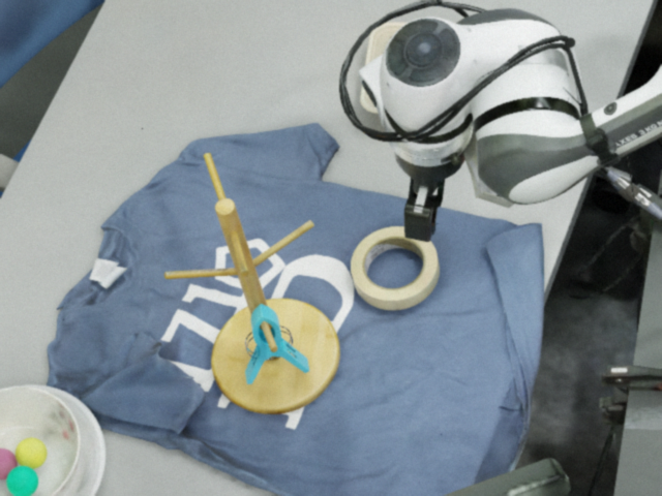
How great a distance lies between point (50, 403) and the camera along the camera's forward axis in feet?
8.577

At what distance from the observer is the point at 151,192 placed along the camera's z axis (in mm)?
2837

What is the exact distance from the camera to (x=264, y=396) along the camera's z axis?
8.615ft

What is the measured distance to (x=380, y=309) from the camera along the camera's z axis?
8.814 feet

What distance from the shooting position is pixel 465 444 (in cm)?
256.2

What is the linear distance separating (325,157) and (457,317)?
0.317m

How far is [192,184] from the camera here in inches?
111.55

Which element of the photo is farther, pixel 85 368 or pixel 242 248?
pixel 85 368

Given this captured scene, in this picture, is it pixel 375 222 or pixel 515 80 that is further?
pixel 375 222

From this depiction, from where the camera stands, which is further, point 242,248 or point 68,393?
point 68,393

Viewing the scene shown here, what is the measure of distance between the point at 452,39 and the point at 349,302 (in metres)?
0.806

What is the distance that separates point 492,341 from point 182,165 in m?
0.511

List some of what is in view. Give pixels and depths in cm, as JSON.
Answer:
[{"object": "teal clip", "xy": [286, 347], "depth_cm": 258.3}, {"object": "green ball", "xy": [18, 483], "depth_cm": 257.5}, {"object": "yellow ball", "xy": [32, 455], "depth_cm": 259.5}]

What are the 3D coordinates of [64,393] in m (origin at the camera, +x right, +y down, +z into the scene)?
(-0.337, 0.184, 2.660)

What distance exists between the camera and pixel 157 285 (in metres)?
2.755

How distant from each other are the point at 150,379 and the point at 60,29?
0.855 meters

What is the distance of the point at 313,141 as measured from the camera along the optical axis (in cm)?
283.3

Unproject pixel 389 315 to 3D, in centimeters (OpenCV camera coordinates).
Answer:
(7.4, 8.6, 267.9)
